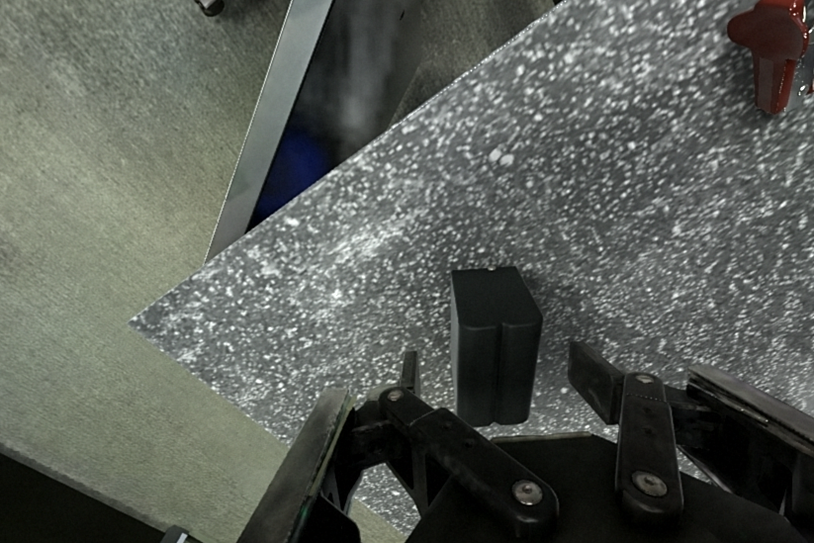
What depth does the camera see the black battery block at? Report lengths in cm. Answer in a sentence. Seen from the camera, the black battery block lies at a depth of 16.5 cm.
Whats the length of the black battery block
Report lengths in cm. Answer in a sentence. The true length of the black battery block, not its pixel size, is 9.0 cm.
